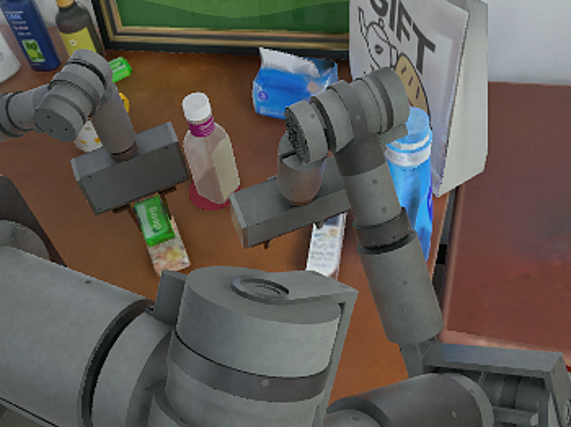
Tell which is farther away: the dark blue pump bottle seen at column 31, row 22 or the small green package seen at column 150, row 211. Seen from the camera, of the dark blue pump bottle seen at column 31, row 22 and the small green package seen at column 150, row 211 the further one is the dark blue pump bottle.
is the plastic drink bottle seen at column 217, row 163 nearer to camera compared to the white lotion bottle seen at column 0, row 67 yes
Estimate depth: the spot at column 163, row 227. From the viewpoint of this photo, the spot at column 163, row 227 is 1.053 meters away.
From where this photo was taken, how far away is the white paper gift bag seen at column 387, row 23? Seen from the camera, the white paper gift bag seen at column 387, row 23 lies at a depth of 1.068 meters.
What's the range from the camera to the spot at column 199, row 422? From the lens, the spot at column 199, row 422 is about 0.381 meters away.
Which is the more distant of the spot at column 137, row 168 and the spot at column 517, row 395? Between the spot at column 137, row 168 and the spot at column 517, row 395, the one lying at greater depth is the spot at column 137, row 168.
